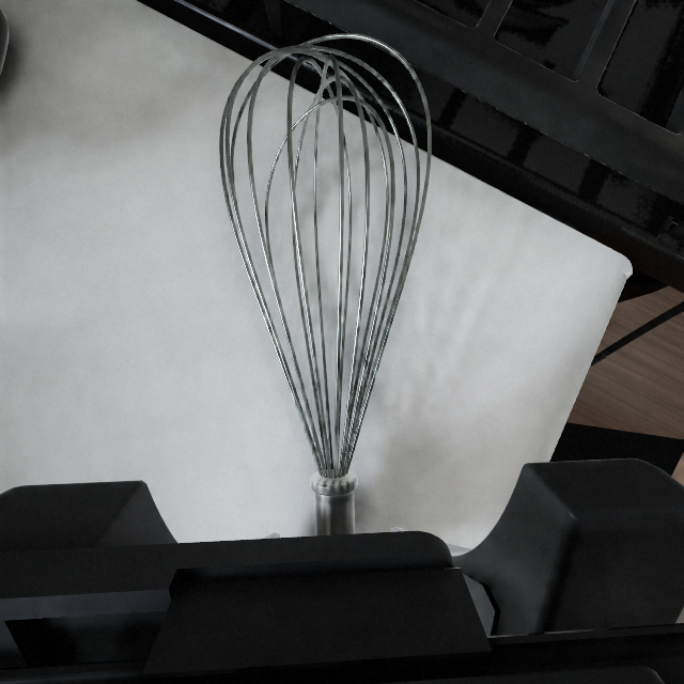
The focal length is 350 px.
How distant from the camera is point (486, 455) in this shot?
0.537 feet

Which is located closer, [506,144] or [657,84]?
[506,144]

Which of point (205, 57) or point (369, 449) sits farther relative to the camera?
point (205, 57)

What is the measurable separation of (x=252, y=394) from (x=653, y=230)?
22.7 cm

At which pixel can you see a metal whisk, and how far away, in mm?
(342, 484), 129 mm

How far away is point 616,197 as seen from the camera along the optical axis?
18.7cm

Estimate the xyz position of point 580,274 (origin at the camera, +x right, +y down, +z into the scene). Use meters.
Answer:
(0.122, -0.035, 0.178)

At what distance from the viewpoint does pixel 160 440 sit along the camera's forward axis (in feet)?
0.52

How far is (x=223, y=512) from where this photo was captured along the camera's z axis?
0.15 metres

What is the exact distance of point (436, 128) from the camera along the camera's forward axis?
0.19 meters

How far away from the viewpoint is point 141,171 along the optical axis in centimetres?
17.2

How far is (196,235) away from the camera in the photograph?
17.0cm

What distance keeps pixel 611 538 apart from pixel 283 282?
150 millimetres

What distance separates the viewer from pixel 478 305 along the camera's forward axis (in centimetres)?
17.3

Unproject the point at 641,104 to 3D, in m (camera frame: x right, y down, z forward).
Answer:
(0.196, -0.156, 0.227)

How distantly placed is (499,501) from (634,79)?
0.28 m

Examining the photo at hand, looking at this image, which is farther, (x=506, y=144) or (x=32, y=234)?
(x=506, y=144)

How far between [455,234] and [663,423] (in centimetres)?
137.4
